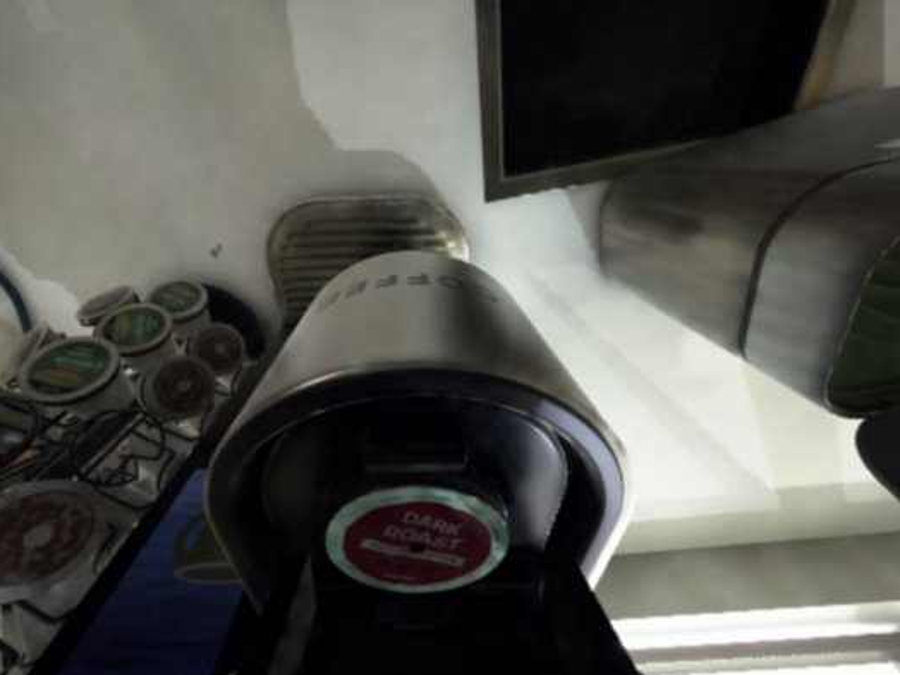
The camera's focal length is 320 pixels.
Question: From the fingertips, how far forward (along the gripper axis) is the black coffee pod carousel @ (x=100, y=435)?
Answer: About 14.4 cm, forward only.

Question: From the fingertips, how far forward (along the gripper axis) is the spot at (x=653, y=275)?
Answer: About 19.5 cm, forward only.

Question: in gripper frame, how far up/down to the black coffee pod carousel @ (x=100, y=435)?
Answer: The up/down offset of the black coffee pod carousel @ (x=100, y=435) from the tool axis, in the end effector's frame, is 4.5 cm down.

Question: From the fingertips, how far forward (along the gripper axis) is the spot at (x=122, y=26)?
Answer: About 23.5 cm, forward only.

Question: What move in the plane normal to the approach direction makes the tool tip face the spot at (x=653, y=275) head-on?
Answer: Approximately 19.9 cm to the right and 7.4 cm up.

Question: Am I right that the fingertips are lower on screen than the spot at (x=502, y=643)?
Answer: No.

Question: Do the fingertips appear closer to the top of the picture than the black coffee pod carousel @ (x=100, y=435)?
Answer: No.

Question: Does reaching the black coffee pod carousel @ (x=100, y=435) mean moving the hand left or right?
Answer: Left, as far as I can tell.

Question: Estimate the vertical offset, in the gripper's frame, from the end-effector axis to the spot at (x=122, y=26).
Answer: 26.6 cm up in the tool frame.

